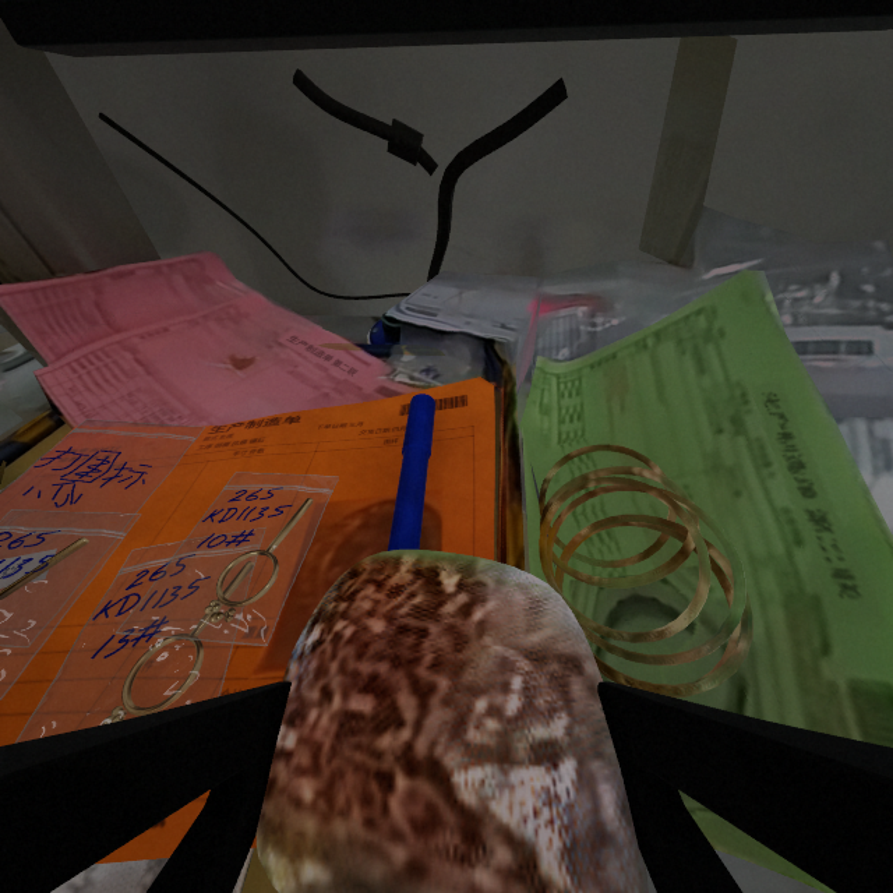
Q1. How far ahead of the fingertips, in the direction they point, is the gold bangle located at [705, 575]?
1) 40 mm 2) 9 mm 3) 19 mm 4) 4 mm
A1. 1

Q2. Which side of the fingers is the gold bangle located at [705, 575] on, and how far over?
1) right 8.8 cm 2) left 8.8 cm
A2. 1

